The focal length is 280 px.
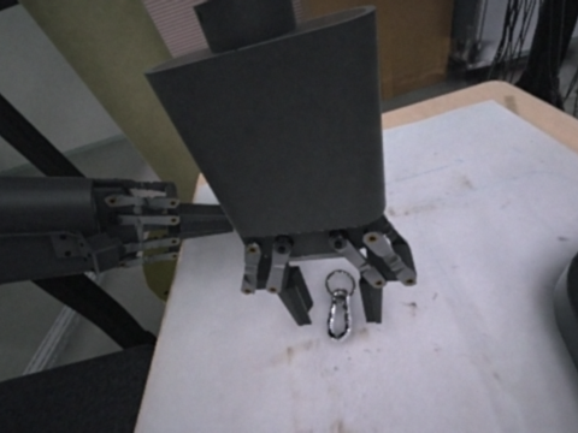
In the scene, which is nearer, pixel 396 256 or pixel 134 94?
pixel 396 256

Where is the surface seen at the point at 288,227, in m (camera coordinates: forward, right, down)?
(0.157, 0.001, 0.006)

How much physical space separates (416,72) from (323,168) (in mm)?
2005

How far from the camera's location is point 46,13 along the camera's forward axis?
1.380ft

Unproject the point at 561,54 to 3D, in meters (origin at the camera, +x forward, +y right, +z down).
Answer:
(0.921, 0.974, -0.577)

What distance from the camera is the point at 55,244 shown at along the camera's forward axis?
0.826ft

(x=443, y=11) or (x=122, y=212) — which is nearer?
(x=122, y=212)

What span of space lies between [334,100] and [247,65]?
34mm

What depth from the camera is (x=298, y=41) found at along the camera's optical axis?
9.6 cm

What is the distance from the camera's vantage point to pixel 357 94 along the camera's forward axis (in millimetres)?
106

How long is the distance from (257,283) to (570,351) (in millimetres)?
230

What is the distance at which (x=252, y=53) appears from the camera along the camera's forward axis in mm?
101

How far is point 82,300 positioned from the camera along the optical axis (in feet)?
1.586

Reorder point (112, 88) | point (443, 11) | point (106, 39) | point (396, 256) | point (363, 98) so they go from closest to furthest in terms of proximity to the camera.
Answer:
1. point (363, 98)
2. point (396, 256)
3. point (106, 39)
4. point (112, 88)
5. point (443, 11)

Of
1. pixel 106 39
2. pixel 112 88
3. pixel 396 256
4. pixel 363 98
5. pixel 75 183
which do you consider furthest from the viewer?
pixel 112 88

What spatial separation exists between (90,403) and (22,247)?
400mm

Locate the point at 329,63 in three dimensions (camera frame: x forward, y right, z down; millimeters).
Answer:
(99, 15, -55)

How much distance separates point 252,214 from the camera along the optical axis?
0.155 m

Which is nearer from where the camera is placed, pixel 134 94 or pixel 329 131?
pixel 329 131

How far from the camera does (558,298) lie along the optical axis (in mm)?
200

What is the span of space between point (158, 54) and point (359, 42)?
516 mm

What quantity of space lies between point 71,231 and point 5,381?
0.597 meters

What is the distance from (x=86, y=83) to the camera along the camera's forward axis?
49.9cm
